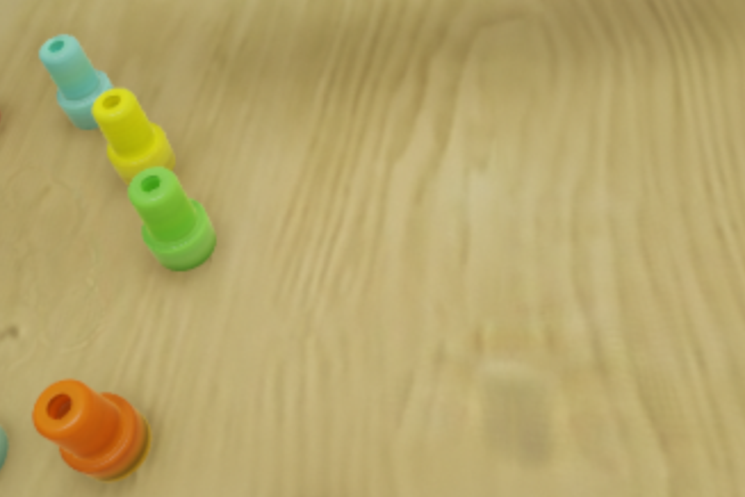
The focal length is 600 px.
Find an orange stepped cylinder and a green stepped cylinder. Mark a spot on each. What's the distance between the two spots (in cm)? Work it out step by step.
Orange stepped cylinder: at (80, 416), depth ~ 17.0 cm
Green stepped cylinder: at (181, 220), depth ~ 21.8 cm
Offset across the image ~ 6.5 cm
Depth offset = 21.8 - 17.0 = 4.8 cm
Straight-line distance = sqrt(offset across the image**2 + depth offset**2) = sqrt(6.5**2 + 4.8**2) = 8.1 cm
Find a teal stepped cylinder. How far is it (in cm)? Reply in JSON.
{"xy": [62, 62], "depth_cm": 26.1}
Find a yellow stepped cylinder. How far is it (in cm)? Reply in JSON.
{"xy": [117, 121], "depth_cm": 23.5}
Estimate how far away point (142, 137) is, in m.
0.246
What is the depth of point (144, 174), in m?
0.213
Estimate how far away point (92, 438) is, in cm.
17.6
